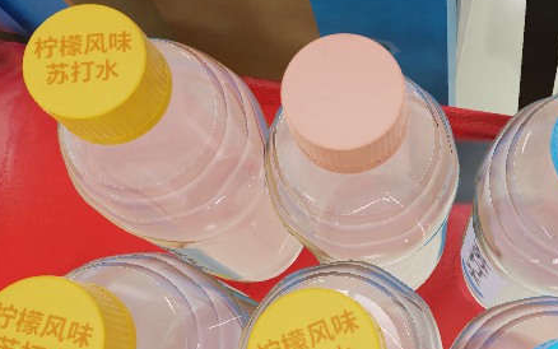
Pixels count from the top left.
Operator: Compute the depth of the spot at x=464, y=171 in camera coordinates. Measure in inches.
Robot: Approx. 14.9 in
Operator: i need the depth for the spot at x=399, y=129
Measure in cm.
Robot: Approx. 19.1 cm
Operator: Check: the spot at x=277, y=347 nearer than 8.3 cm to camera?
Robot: No
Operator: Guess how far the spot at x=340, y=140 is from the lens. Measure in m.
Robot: Approx. 0.185 m
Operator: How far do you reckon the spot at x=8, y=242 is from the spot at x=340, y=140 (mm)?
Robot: Approx. 269 mm
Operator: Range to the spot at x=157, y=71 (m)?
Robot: Approx. 0.206 m
